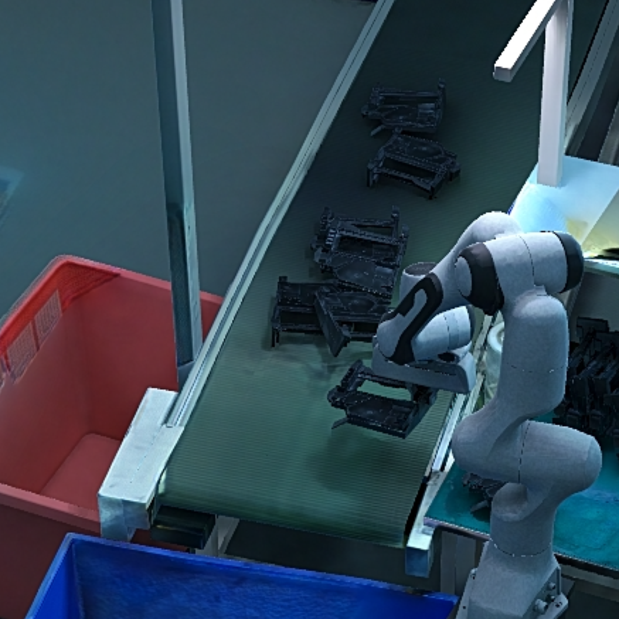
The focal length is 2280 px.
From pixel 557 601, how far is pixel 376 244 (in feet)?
3.620

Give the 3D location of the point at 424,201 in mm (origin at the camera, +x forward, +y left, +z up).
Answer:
(5066, -255, 239)

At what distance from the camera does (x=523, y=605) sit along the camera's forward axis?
3.960 meters

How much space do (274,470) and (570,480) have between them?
2.560 feet

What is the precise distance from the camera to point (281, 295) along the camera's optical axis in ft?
15.582

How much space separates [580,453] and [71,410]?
208.2 cm

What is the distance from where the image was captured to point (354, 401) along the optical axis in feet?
14.206

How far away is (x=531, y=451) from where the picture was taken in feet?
12.544

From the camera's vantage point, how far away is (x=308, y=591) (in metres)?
4.418

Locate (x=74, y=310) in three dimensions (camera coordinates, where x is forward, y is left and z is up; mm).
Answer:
(5522, 570, -3)

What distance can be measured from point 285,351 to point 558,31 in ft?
3.023

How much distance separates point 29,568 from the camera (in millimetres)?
5029

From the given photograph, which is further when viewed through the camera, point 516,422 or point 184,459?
point 184,459

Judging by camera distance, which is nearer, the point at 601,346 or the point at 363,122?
the point at 601,346

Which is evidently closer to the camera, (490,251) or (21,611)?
(490,251)

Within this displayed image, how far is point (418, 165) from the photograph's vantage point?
5.109 meters

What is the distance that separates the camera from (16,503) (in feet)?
15.853

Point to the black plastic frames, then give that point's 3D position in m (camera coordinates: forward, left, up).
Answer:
[424, 150], at (5.140, -0.258, 0.357)
